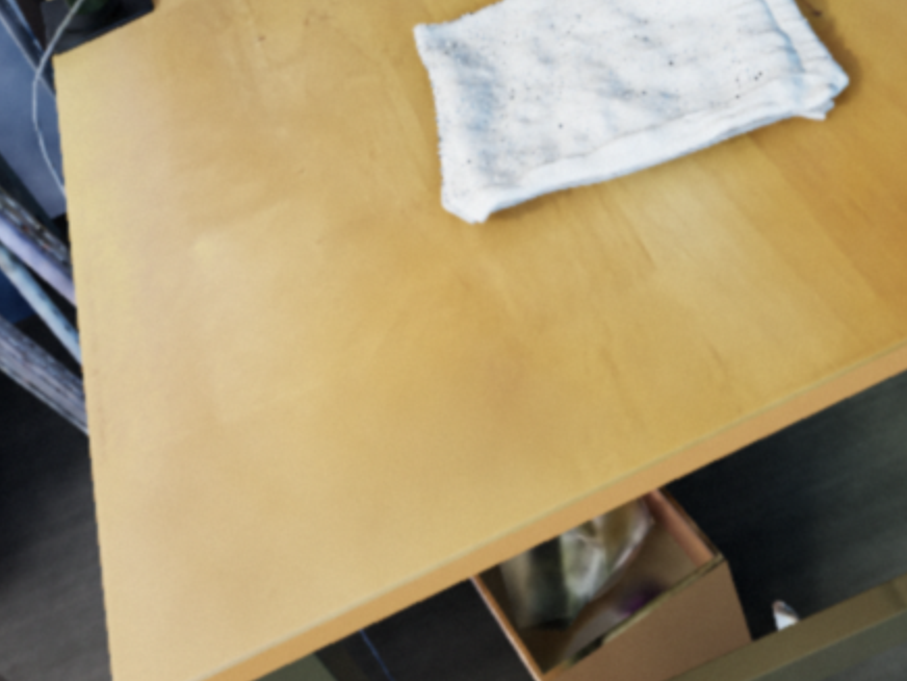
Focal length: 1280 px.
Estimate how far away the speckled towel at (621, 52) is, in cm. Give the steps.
True size ≈ 20.8 cm
Edge pixels: (435, 110), (794, 0)
Size in the image = sqrt((794 - 435)^2 + (110 - 0)^2) = 375 px
Depth = focal length * true size / size in the image = 1280 * 20.8 / 375 = 71.0 cm
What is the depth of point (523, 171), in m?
0.677
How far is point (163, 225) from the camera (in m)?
0.771
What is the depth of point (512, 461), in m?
0.576
